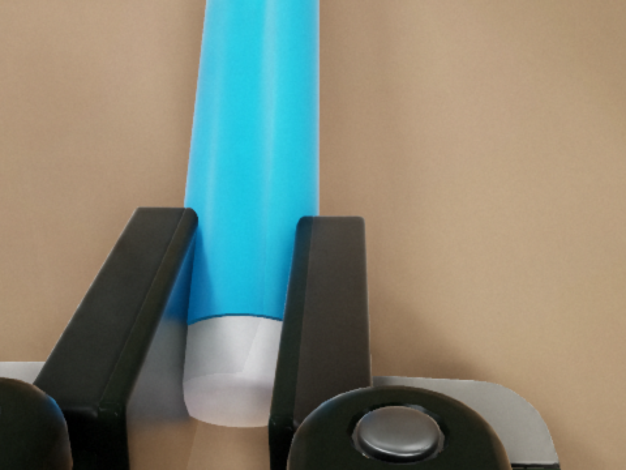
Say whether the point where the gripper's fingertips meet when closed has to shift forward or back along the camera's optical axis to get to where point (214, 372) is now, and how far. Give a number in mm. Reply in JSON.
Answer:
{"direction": "back", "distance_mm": 17}

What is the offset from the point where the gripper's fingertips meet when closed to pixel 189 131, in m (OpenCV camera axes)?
(-0.013, -0.024, 0.040)

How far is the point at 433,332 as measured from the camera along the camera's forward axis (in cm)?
11.3

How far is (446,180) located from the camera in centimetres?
12.4

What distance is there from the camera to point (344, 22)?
0.454ft

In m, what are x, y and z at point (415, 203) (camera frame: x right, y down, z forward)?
(0.016, -0.005, 0.123)

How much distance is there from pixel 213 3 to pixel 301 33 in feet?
0.041

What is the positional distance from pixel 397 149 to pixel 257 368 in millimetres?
63

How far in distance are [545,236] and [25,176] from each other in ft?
0.266

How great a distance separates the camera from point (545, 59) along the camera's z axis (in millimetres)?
134

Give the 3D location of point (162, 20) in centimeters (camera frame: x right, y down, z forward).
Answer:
(-2.6, -3.7, 13.9)

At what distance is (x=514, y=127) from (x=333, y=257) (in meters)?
0.066

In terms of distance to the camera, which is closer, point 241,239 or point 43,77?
point 241,239

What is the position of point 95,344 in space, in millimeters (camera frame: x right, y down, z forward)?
(-16, 8, 58)

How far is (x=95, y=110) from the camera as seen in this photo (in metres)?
0.131

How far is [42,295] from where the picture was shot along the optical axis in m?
0.117

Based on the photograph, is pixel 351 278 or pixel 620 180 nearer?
pixel 351 278

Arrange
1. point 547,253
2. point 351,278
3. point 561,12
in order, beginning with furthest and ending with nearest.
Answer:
point 561,12 > point 547,253 > point 351,278

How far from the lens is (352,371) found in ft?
0.183

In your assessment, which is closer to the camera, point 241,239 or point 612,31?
point 241,239

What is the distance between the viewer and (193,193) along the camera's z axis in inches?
3.32

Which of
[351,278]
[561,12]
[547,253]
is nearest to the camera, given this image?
[351,278]

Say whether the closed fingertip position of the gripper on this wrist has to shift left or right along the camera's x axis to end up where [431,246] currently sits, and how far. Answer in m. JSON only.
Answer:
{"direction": "right", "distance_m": 0.024}

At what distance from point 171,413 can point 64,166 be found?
0.227ft

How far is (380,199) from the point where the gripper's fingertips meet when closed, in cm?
4.0

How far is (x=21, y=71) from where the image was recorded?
0.135 meters

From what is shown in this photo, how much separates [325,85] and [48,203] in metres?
0.048
